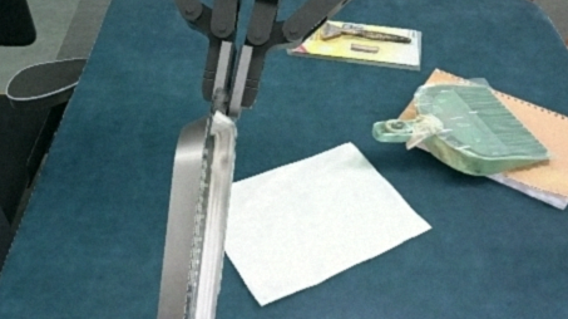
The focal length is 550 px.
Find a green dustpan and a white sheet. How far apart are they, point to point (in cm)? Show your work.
Green dustpan: pixel (449, 119), depth: about 62.9 cm
White sheet: pixel (306, 237), depth: about 56.2 cm
Gap across the image: about 21.4 cm
Depth gap = 62.9 - 56.2 = 6.7 cm
Straight-line distance = sqrt(gap across the image^2 + depth gap^2) = sqrt(21.4^2 + 6.7^2) = 22.4 cm
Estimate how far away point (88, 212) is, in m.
0.58
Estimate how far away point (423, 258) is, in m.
0.55
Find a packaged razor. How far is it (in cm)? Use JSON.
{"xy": [399, 47], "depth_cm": 79.9}
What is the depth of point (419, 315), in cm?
50.6
